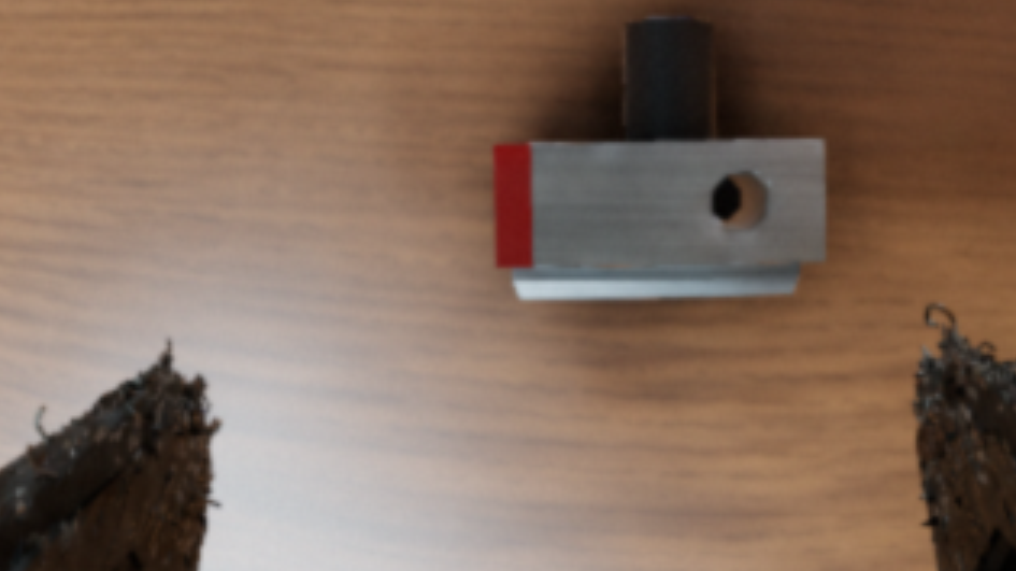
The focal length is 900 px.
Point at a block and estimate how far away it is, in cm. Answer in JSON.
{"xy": [585, 217], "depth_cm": 12.9}
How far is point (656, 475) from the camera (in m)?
0.152
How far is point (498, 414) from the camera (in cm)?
15.4
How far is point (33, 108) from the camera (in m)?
0.160
